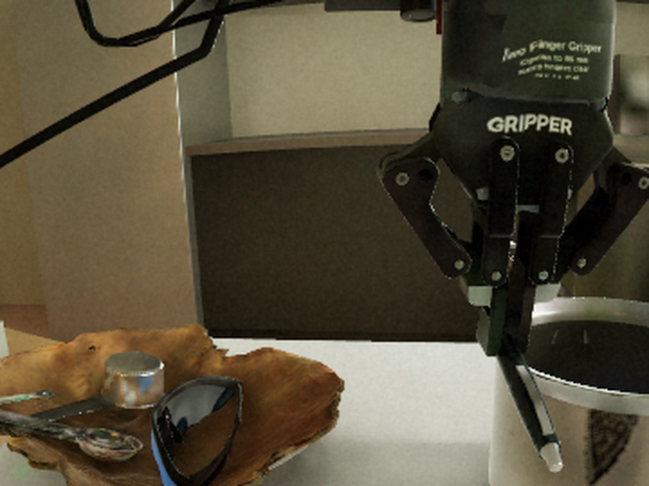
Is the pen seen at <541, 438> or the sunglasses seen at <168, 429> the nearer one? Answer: pen
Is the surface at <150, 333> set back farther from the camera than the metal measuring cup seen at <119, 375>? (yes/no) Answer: yes
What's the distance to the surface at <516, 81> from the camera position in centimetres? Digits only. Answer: 24.8
